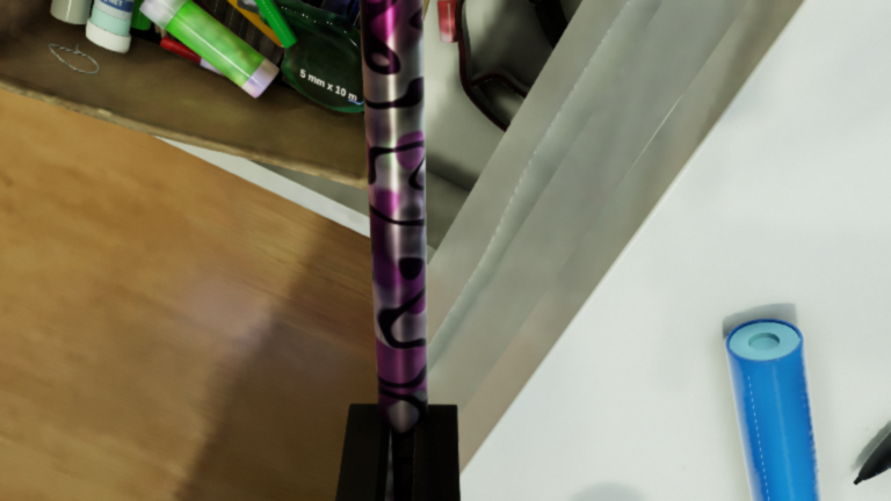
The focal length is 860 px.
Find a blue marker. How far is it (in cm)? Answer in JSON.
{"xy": [782, 465], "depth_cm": 23.9}
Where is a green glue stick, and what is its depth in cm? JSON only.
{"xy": [167, 13], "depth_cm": 42.8}
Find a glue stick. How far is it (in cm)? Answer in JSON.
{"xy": [103, 20], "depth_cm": 44.0}
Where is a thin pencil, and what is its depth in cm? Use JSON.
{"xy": [403, 405], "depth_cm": 13.1}
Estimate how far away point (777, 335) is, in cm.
23.2
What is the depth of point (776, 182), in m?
0.222
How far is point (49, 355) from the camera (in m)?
1.148
